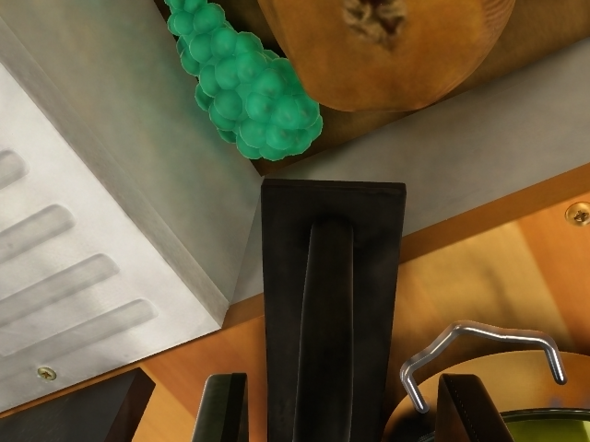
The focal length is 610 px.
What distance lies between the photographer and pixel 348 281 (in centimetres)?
12.9

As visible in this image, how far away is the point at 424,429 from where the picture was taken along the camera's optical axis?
0.534 feet

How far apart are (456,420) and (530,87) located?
13.3cm

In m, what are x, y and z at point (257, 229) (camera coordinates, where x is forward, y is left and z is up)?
(0.225, 0.014, -0.003)

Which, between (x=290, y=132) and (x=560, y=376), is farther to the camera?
(x=290, y=132)

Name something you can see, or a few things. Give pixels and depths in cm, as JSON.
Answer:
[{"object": "black rectangular slab", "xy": [309, 279], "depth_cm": 12.9}, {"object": "green toy", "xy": [239, 95], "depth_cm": 21.4}]

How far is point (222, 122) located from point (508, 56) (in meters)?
0.10

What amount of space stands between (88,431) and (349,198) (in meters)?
0.11

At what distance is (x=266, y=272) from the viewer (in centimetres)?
15.8

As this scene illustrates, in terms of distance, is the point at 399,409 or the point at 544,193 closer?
the point at 544,193

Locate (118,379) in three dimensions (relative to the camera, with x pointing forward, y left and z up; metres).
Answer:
(0.194, 0.056, -0.051)

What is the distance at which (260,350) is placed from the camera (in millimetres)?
183

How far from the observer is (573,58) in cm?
19.8

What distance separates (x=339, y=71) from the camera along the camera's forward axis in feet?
0.57

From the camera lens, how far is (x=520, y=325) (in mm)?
167

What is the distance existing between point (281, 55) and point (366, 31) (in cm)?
6.9

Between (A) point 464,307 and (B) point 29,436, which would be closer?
(A) point 464,307

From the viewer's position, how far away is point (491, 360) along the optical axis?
16.6cm
